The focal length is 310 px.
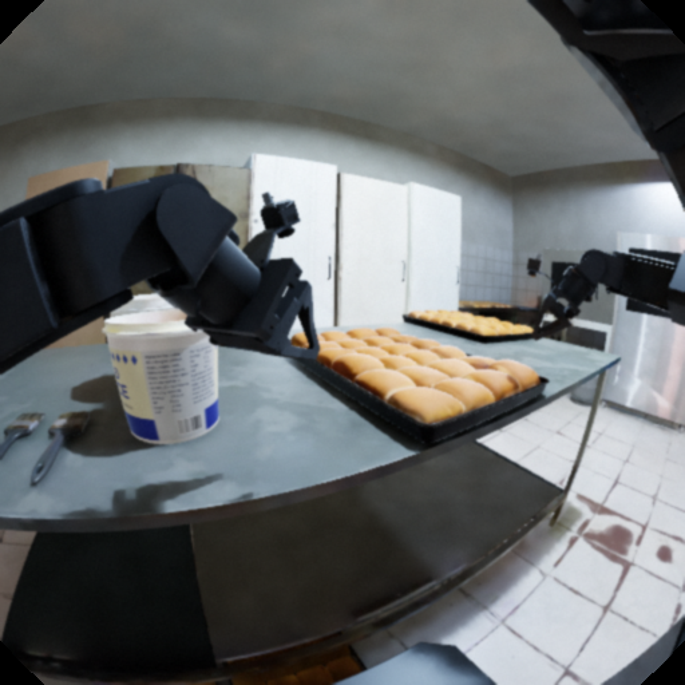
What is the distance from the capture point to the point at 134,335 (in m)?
0.31

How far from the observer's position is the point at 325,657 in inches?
22.04

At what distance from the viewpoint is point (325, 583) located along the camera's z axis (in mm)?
694

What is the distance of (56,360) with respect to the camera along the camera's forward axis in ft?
2.24

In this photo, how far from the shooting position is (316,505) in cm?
104.8

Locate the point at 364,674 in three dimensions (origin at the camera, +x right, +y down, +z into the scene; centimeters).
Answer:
(4.8, 72.2, 40.0)

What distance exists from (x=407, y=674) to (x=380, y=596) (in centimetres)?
26.4

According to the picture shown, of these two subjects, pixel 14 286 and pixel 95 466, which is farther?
pixel 95 466

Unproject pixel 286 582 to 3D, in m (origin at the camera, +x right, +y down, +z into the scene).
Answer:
(-0.156, 0.676, 0.690)

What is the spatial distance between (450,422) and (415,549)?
0.70m

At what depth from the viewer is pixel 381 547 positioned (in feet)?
2.75

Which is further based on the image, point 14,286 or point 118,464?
point 118,464

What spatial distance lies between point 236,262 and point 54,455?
0.37 m

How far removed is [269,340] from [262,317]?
2.1 cm

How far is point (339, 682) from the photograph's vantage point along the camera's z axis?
379 mm

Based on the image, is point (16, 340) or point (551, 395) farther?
point (551, 395)

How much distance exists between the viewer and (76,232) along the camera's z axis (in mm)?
109

